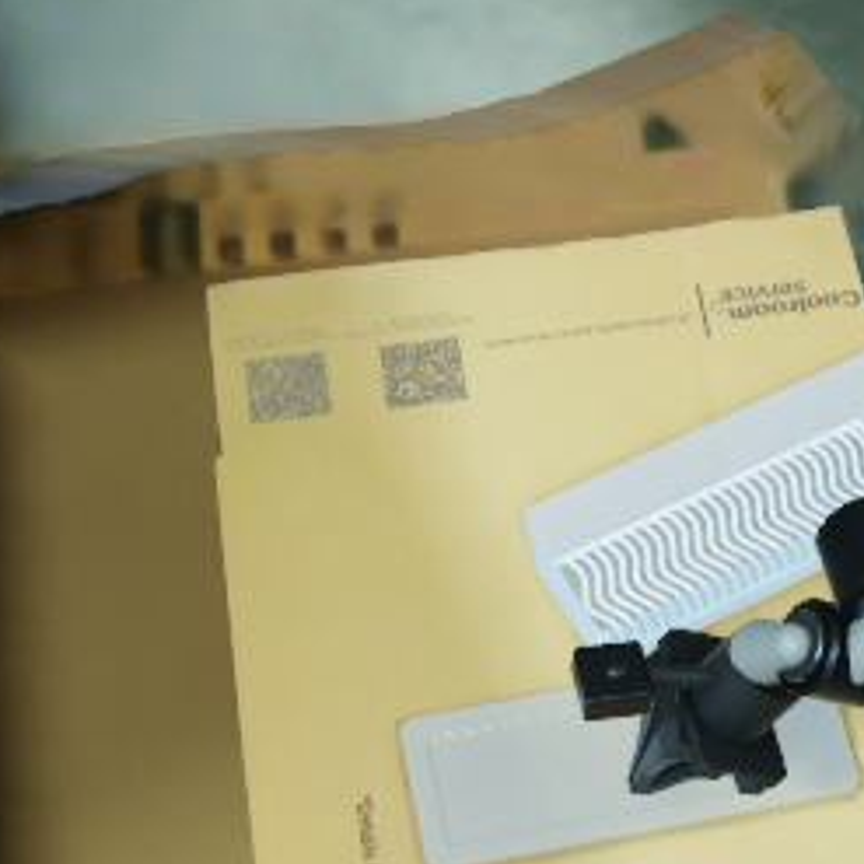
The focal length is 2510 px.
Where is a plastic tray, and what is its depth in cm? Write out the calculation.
Location: (834, 393)
Opposite edges: (710, 418), (788, 587)
Span in pixels = sqrt((788 - 710)^2 + (587 - 418)^2) = 186 px
Real span ≈ 12.4 cm
Depth = focal length * real span / span in pixels = 2510 * 12.4 / 186 = 167.3 cm
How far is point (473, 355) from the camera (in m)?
1.781
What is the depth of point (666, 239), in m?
1.833
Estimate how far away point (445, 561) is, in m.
1.696
